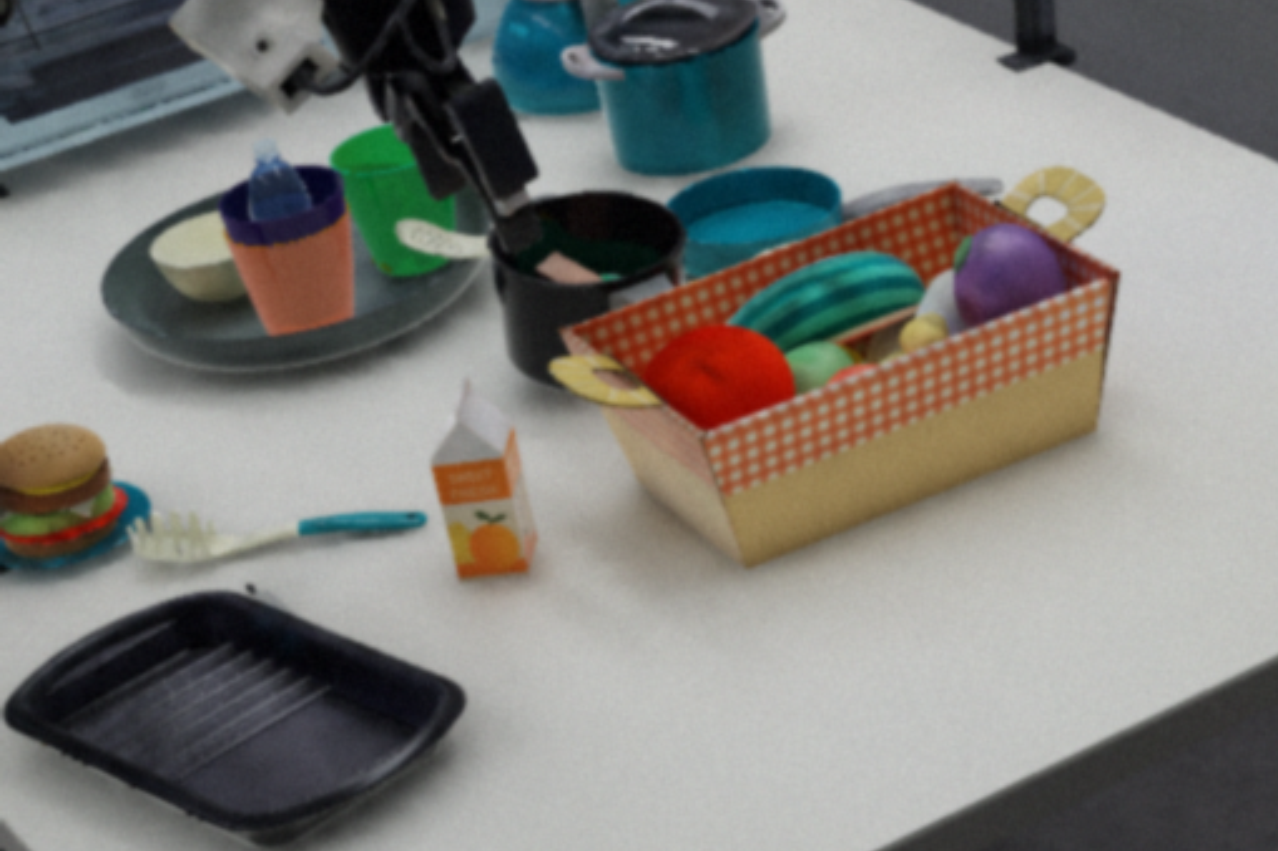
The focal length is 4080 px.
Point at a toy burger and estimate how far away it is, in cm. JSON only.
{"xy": [61, 515], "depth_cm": 230.0}
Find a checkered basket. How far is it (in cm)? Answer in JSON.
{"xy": [937, 402], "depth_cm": 218.4}
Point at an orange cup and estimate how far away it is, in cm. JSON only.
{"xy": [279, 294], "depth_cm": 246.8}
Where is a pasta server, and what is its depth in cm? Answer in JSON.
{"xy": [164, 545], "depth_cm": 227.3}
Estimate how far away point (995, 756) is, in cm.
198.0
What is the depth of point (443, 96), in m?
2.085
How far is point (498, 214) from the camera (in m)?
2.117
